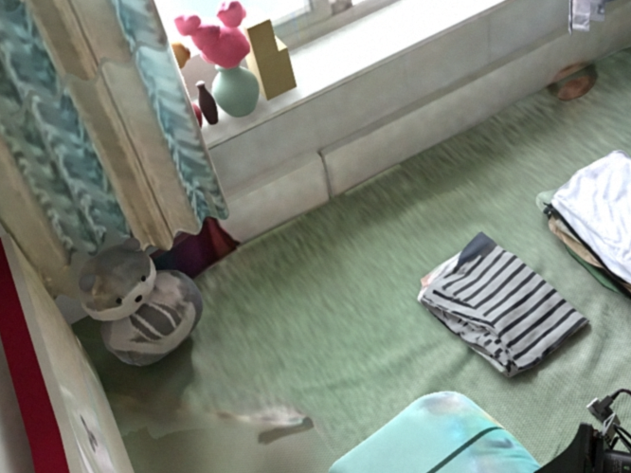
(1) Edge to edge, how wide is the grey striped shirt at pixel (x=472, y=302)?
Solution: 1.1 feet
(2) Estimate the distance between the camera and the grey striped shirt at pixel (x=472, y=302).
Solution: 6.3 feet
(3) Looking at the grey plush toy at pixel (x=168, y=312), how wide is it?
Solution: 0.7 feet
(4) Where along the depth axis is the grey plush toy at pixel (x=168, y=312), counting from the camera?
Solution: 6.2 feet
